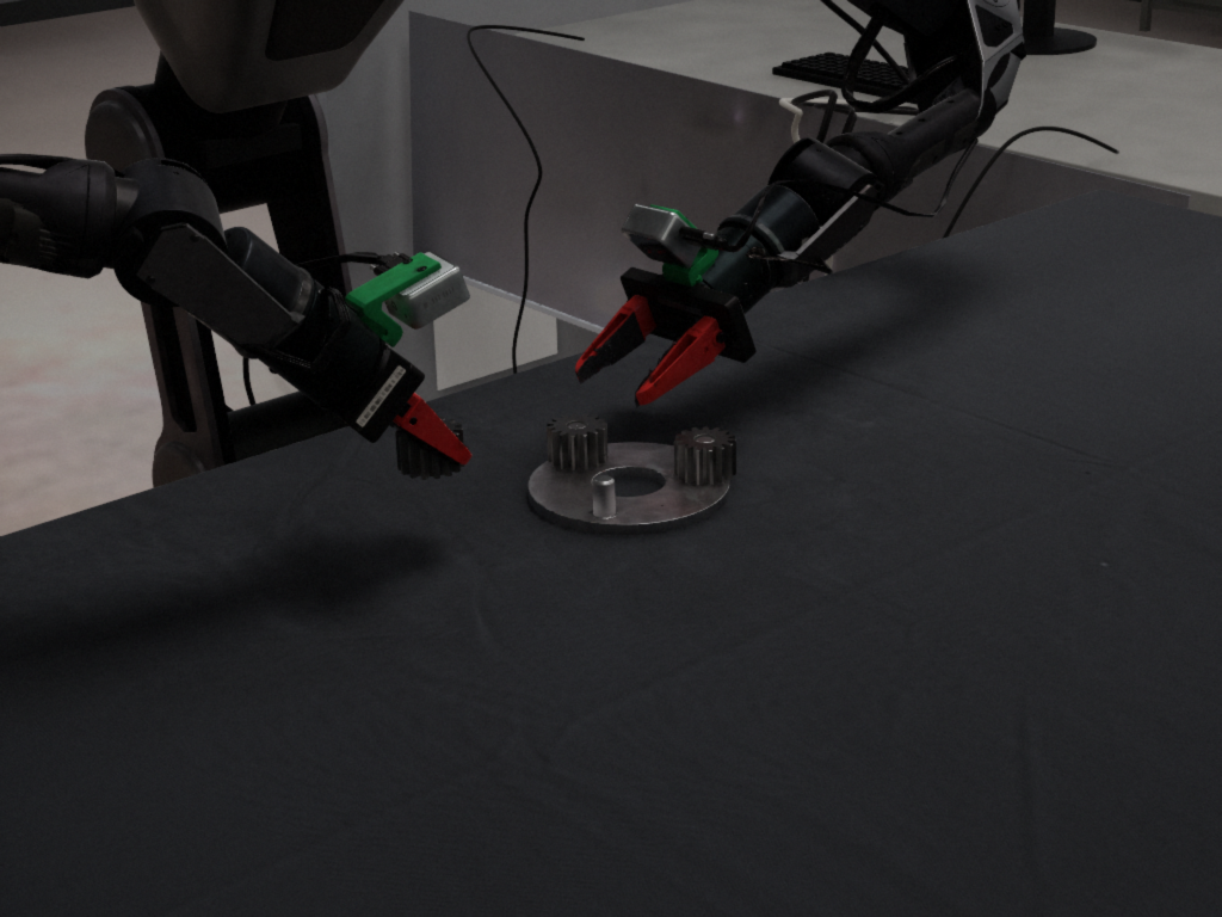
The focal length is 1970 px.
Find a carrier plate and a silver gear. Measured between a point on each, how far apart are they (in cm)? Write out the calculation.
Carrier plate: at (582, 510), depth ≈ 130.1 cm
Silver gear: at (702, 467), depth ≈ 133.0 cm
Offset in the image plane ≈ 8.5 cm
Depth offset = 133.0 - 130.1 = 2.9 cm
Distance = √(offset in the image plane² + depth offset²) = √(8.5² + 2.9²) = 9.0 cm
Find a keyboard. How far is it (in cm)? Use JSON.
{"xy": [834, 63], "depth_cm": 310.4}
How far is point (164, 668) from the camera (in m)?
1.136
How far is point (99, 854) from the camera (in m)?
0.965
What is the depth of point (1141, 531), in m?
1.270
